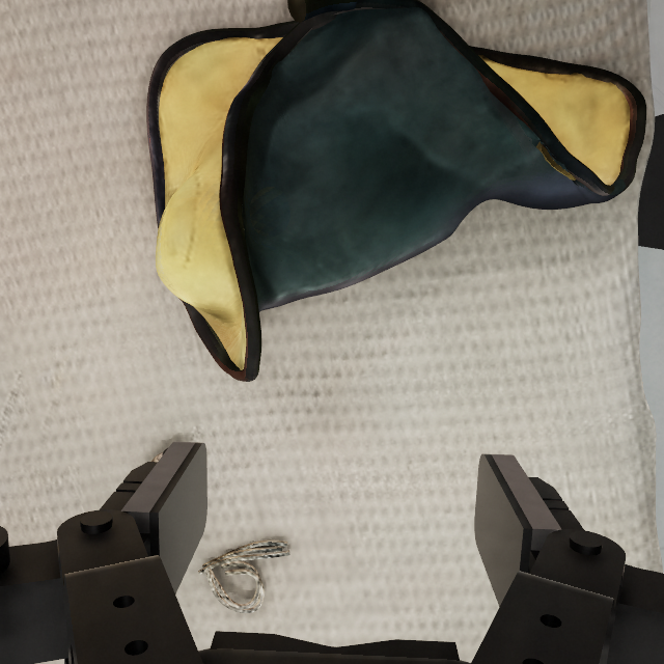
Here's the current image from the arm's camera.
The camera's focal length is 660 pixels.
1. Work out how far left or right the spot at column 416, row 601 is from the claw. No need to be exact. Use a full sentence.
To line the gripper up with the spot at column 416, row 601, it needs to move 4 centimeters to the right.
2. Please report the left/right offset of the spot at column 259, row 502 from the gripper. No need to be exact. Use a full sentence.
The TCP must translate sideways to align with the spot at column 259, row 502, by 5 centimeters to the left.
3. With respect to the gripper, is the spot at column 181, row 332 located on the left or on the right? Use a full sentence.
The spot at column 181, row 332 lies to the gripper's left.
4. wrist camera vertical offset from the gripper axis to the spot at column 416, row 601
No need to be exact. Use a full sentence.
For the arm to point straight at the spot at column 416, row 601, its up/down shift in the gripper's own frame is 19 centimeters down.
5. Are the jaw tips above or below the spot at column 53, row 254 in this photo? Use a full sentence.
In the photo, the jaw tips are below the spot at column 53, row 254.
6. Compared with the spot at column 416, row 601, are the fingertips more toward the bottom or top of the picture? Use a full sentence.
The fingertips are closer to the top edge than the spot at column 416, row 601.
